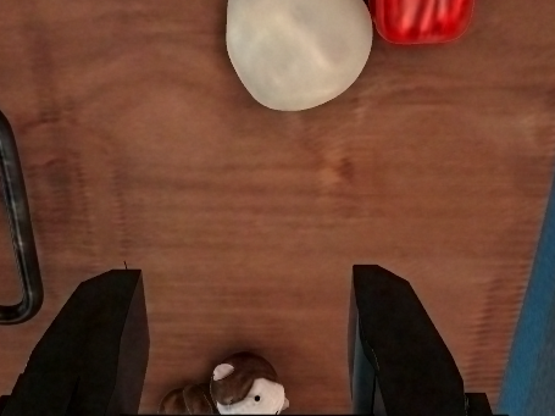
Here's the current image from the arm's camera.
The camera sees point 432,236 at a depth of 327 millimeters.
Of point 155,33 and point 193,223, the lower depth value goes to point 155,33.
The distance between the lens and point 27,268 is 293 millimeters.
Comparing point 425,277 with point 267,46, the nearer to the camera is point 267,46.
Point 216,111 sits 300 millimeters from the camera.
